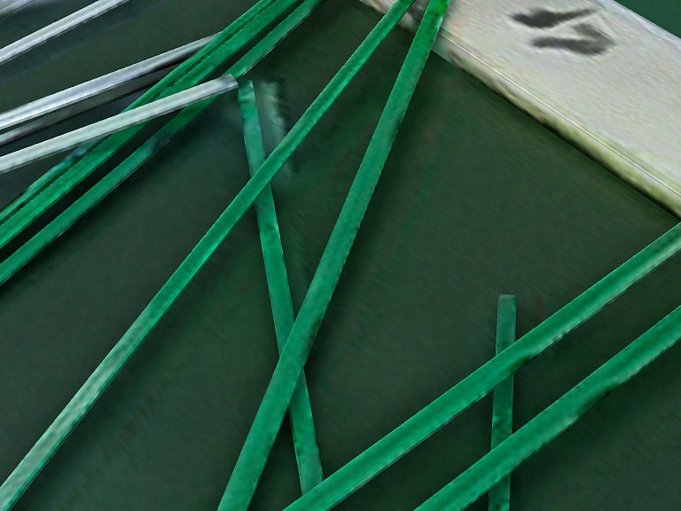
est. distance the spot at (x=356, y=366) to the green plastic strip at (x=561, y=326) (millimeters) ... 35
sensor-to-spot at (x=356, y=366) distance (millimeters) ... 202
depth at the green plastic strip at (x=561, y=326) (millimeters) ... 194
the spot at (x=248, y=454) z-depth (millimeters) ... 184
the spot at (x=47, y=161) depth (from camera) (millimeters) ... 243
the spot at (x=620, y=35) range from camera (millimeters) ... 260
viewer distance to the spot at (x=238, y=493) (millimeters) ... 179
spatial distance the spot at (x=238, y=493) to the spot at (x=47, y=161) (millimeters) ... 94
